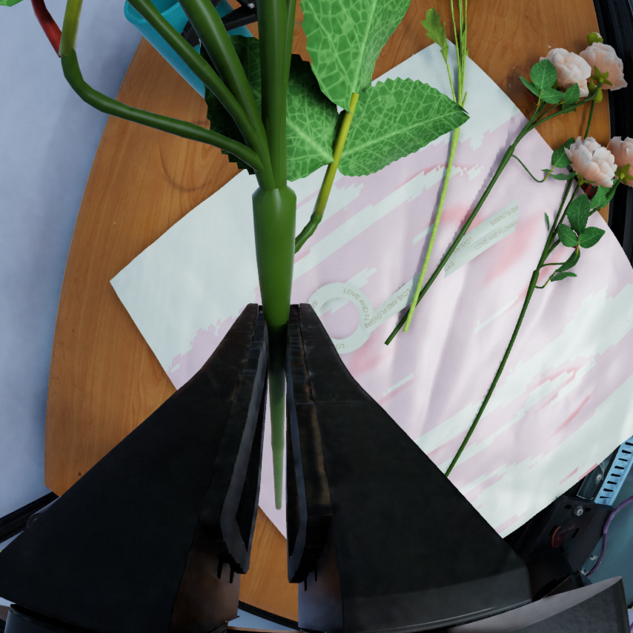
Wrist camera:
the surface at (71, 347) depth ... 18.3 inches
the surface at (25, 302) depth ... 16.4 inches
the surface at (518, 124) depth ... 13.7 inches
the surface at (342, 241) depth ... 15.3 inches
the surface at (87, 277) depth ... 17.9 inches
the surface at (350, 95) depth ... 2.2 inches
